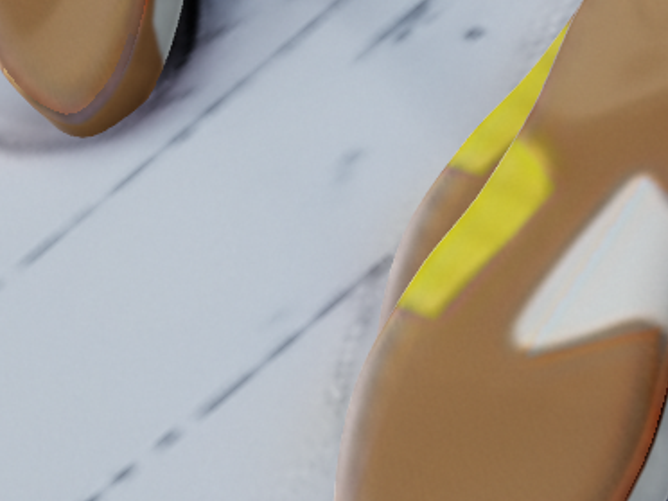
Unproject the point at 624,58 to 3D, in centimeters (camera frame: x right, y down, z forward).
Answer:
(8.4, -5.6, 73.9)

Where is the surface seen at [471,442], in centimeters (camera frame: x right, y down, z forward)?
(3.8, 5.3, 70.1)

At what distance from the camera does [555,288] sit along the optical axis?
2.337 feet

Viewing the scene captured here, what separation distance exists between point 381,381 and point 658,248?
0.285ft

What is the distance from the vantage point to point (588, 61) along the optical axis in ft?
2.442

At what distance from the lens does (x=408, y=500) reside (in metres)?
0.705

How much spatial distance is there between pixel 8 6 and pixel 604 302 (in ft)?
1.161

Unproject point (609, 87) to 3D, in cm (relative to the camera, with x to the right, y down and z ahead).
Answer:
(7.9, -4.7, 73.7)

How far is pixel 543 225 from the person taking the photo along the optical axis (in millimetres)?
725

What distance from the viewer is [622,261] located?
0.708 meters

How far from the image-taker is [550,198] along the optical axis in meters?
0.728

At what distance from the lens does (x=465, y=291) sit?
0.725 meters

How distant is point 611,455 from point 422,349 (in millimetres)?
70

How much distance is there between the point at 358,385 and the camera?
2.383 feet

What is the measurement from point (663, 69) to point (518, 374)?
0.101 metres

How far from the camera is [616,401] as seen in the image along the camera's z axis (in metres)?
0.686
